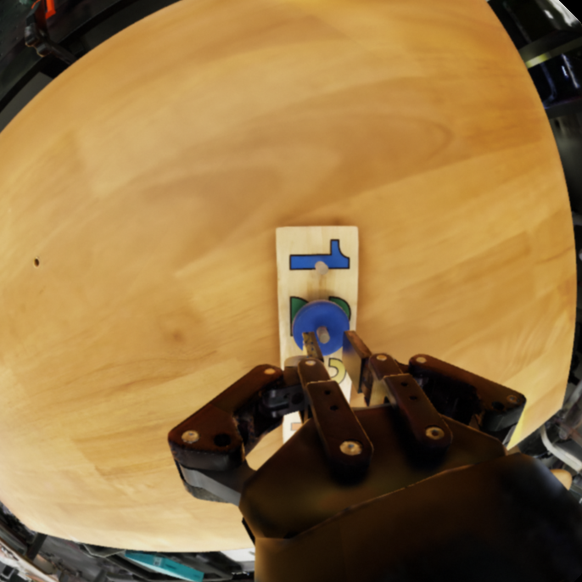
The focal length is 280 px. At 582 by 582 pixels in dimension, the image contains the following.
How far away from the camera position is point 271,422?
4.49 inches

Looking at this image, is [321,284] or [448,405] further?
[321,284]

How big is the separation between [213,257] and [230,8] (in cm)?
20.6

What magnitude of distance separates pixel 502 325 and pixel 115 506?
0.516m

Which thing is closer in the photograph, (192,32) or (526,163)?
(192,32)

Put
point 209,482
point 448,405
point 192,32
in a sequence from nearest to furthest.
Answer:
1. point 209,482
2. point 448,405
3. point 192,32

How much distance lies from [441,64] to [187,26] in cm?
20.5

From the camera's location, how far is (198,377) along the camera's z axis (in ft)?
0.684

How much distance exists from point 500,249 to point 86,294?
13.77 inches

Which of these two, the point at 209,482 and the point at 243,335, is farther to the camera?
the point at 243,335

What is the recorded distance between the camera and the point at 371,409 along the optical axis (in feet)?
0.298

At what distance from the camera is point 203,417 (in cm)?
8.3

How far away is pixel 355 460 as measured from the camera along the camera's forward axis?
0.061 meters

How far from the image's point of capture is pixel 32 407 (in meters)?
0.210

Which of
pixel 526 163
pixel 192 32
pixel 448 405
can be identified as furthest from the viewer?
pixel 526 163

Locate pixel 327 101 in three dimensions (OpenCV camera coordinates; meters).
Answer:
(0.026, -0.132, 0.165)

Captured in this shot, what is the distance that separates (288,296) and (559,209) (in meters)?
0.299

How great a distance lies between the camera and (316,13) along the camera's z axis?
145mm

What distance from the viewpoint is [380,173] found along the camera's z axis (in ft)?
0.591

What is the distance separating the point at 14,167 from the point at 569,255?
573mm

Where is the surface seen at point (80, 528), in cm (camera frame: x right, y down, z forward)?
(-38.3, 43.6, 27.9)

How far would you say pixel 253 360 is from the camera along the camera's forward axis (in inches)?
8.16

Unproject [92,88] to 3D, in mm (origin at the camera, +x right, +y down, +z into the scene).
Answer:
(-156, -165, 145)
